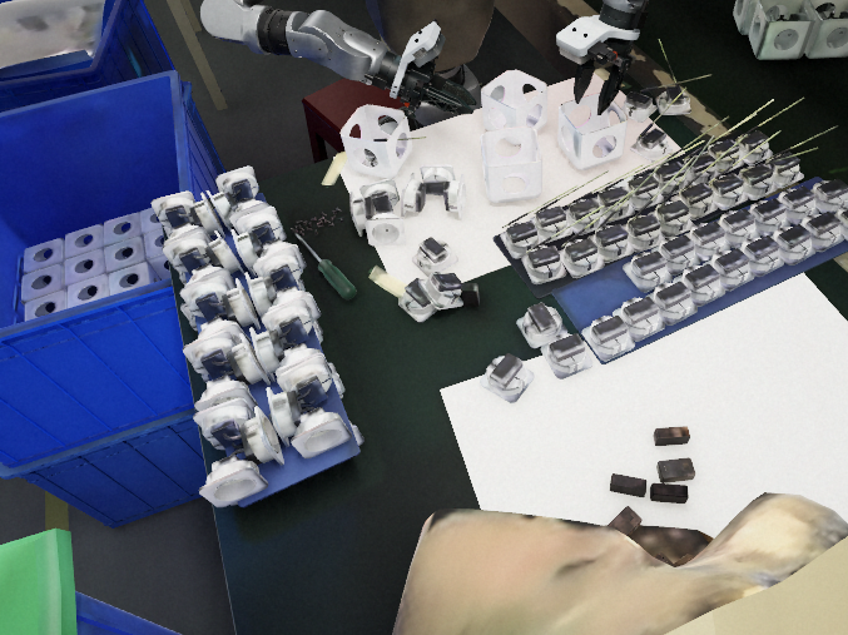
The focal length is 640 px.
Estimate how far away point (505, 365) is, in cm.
73.0
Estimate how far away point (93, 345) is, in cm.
100.1
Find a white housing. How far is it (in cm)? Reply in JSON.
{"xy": [531, 167], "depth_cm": 87.5}
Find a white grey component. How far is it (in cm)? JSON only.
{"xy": [767, 246], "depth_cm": 80.9}
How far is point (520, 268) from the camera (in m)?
0.849
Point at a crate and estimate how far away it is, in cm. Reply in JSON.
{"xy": [143, 452], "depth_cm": 125.7}
